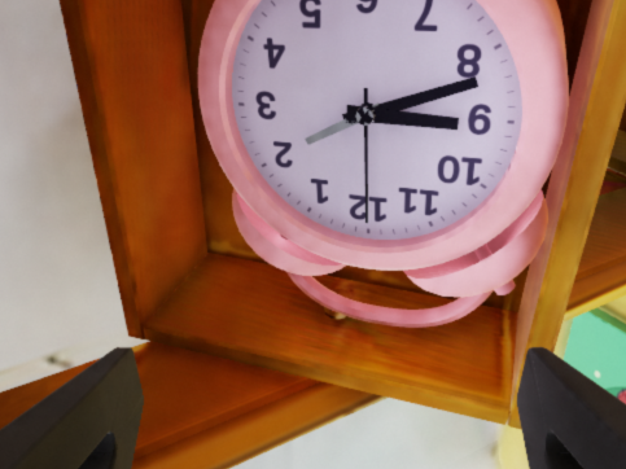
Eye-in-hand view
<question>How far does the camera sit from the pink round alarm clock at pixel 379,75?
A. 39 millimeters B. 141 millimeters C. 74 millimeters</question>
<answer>B</answer>
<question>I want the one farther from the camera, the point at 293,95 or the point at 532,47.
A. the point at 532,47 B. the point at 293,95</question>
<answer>B</answer>
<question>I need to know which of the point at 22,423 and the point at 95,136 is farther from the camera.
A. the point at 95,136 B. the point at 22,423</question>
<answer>A</answer>
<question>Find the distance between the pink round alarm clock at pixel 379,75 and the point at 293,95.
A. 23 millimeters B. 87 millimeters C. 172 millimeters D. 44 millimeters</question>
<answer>A</answer>
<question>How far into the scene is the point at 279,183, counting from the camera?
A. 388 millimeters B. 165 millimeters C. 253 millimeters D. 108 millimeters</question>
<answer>B</answer>
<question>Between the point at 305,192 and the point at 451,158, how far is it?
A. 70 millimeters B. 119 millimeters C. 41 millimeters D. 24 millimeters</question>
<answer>C</answer>
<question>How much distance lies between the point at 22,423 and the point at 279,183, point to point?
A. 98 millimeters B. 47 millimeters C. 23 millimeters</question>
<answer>A</answer>
